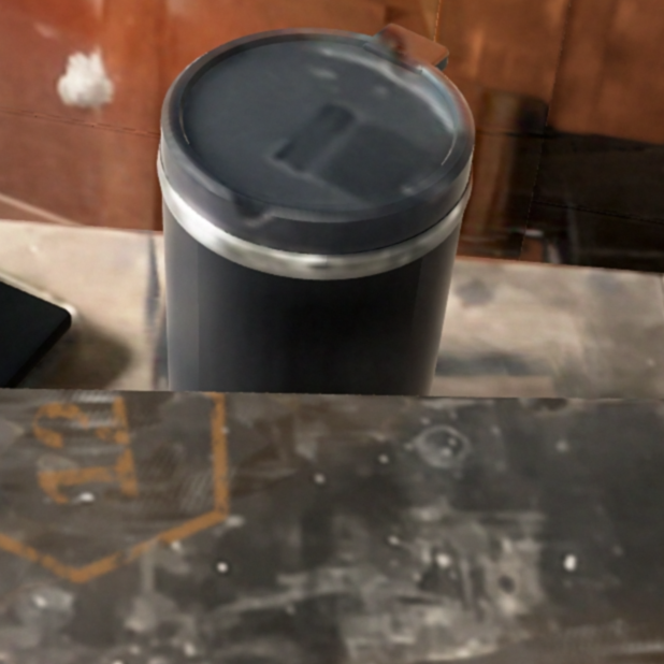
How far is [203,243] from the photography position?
1.634 feet

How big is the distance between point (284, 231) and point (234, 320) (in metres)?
0.04

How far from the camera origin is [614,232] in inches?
55.18

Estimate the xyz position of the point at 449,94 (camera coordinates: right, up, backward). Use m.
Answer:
(0.035, 0.071, -0.520)

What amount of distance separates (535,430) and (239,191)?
0.12m

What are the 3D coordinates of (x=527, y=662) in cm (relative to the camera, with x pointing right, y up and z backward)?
(4.0, -6.8, -35.3)

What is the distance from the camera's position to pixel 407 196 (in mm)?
484

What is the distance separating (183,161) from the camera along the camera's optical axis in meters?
0.49

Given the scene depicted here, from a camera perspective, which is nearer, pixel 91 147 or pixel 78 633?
pixel 78 633

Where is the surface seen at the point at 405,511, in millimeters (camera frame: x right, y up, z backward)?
(16, -40, -381)

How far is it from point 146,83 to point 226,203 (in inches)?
36.58

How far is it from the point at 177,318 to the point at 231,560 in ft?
0.59

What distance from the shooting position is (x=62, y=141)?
1439 millimetres

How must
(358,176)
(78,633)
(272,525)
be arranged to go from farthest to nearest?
1. (358,176)
2. (272,525)
3. (78,633)

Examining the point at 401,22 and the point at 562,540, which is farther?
the point at 401,22

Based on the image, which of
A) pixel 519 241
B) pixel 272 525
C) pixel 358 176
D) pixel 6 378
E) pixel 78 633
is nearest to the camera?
pixel 78 633

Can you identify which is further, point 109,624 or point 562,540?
point 562,540

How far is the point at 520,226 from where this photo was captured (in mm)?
1411

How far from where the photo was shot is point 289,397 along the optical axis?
0.40 meters

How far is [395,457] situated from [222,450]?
1.55 inches

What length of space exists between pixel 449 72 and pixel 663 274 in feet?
2.23

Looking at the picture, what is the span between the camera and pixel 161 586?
1.187 ft

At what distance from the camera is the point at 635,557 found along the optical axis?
37.5 centimetres
